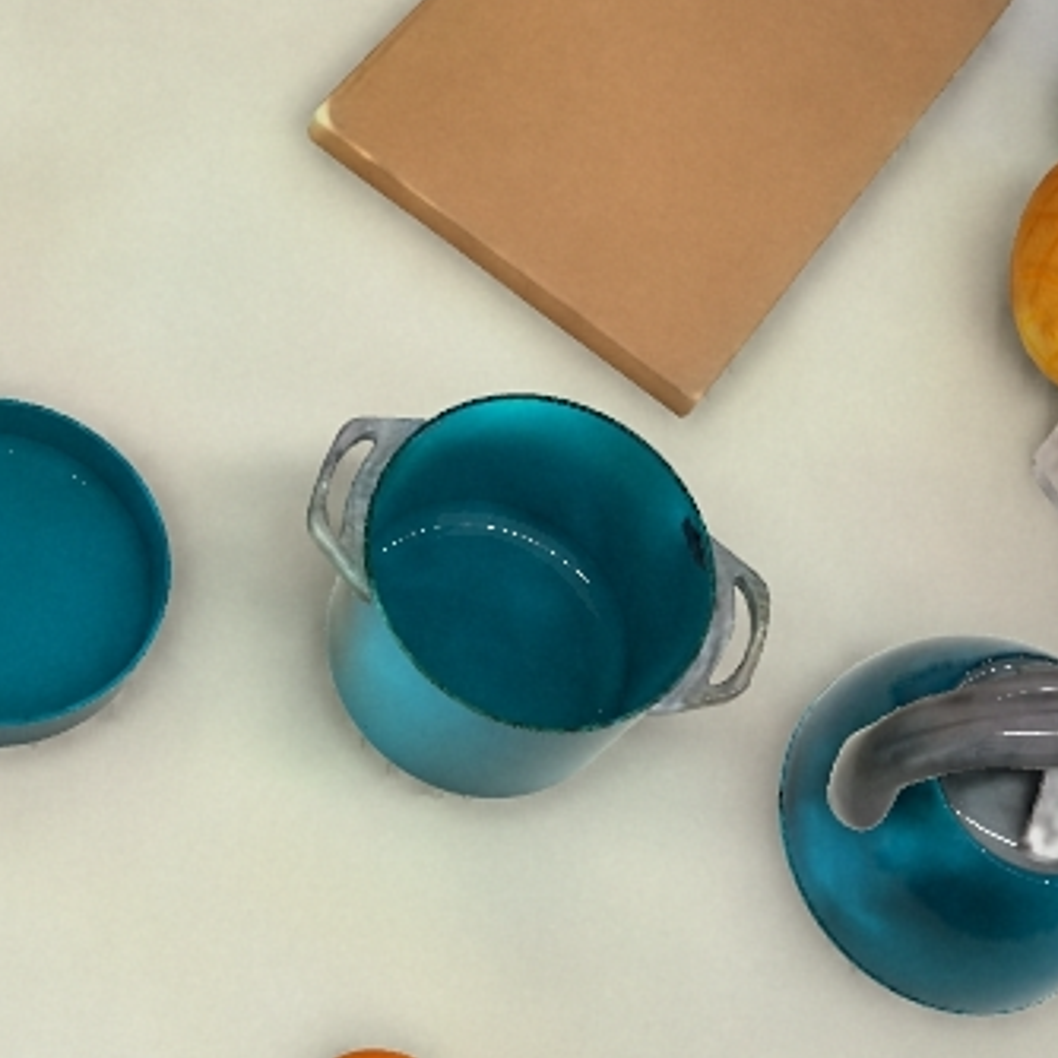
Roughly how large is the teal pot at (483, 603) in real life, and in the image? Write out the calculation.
True size ≈ 13.3 cm
Edges: (326, 626), (734, 557)
Size in the image = √((734 − 326)² + (626 − 557)²) = 414 px
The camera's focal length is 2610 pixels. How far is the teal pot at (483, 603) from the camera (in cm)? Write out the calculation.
Distance from the camera = focal length × true size ÷ size in the image = 2610 × 13.3 ÷ 414 = 83.8 cm
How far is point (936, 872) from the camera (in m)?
0.818
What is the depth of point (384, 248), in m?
0.946
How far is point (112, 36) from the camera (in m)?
0.962
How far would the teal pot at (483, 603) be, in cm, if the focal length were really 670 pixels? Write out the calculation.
Distance from the camera = focal length × true size ÷ size in the image = 670 × 13.3 ÷ 414 = 21.5 cm
